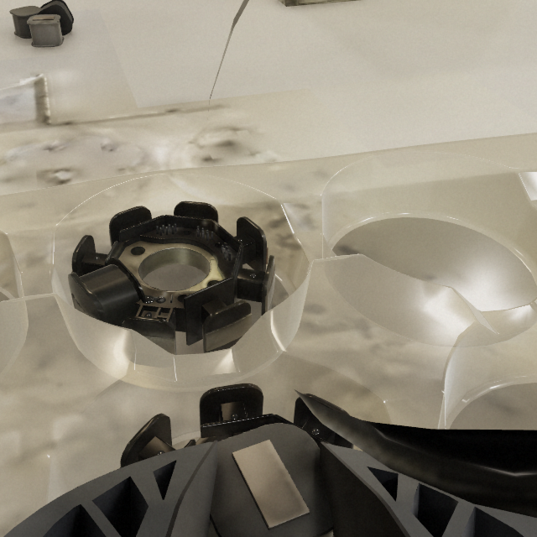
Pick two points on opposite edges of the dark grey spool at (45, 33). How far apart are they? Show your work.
True size ≈ 2.9 cm
Opposite edges: (42, 14), (48, 46)
Size in the image = √((48 - 42)² + (46 - 14)²) = 33 px
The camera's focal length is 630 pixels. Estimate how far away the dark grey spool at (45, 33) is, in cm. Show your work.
Depth = focal length · true size / size in the image = 630 · 2.9 / 33 = 55.4 cm
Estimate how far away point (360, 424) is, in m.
0.018
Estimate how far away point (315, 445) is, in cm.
13.2
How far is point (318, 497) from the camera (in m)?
0.122
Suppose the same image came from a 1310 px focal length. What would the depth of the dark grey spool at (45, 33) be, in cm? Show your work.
Depth = focal length · true size / size in the image = 1310 · 2.9 / 33 = 115.1 cm
